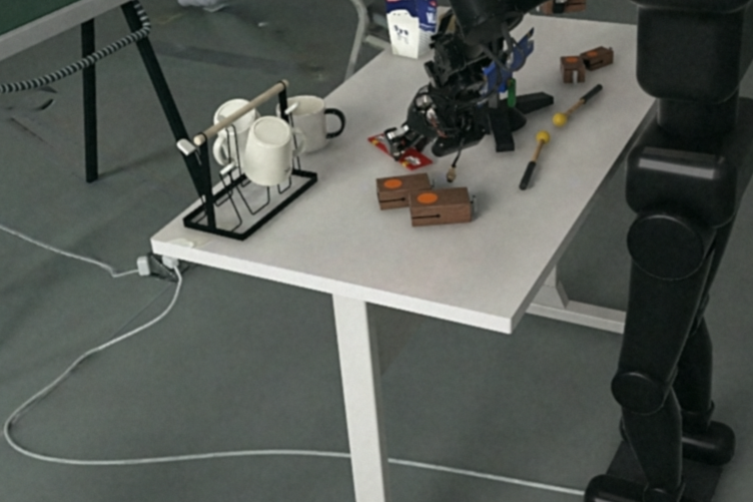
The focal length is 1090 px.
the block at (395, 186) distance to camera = 1.72m
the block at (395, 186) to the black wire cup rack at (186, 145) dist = 0.33m
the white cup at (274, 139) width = 0.08m
